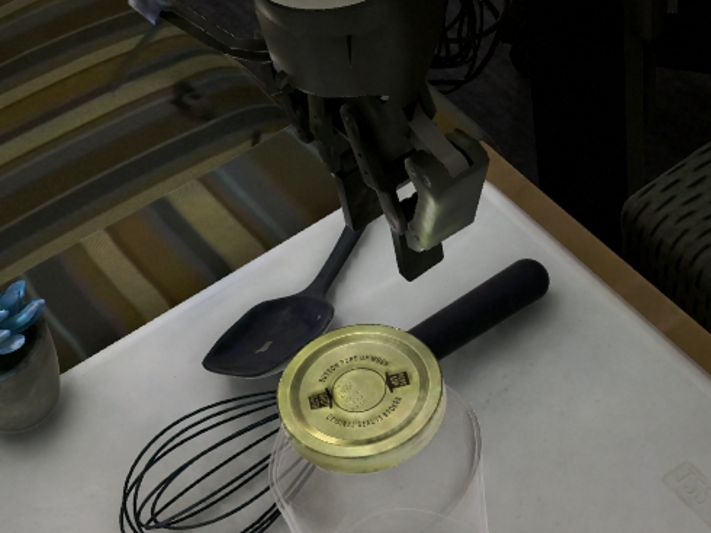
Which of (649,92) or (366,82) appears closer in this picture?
(366,82)

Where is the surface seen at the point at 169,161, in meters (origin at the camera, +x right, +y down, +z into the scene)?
(-0.160, -0.089, 1.322)

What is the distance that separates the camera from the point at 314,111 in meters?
0.674

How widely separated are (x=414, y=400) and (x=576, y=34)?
27.58 inches

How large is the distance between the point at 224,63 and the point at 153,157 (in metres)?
0.148

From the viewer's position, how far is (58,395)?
2.745ft

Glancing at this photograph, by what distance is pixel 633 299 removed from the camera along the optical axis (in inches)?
34.41

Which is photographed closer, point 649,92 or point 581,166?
point 649,92

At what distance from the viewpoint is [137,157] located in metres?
1.331

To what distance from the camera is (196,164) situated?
131.4cm

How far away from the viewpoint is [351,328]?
2.025ft

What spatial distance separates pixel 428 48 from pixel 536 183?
124.7cm

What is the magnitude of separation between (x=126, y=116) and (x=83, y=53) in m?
0.115

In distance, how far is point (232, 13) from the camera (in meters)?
2.157

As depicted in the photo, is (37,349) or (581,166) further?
(581,166)

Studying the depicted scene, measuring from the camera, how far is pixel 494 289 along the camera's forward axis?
813 mm

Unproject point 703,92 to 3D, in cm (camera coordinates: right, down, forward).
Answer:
(42.8, -21.5, 191.0)
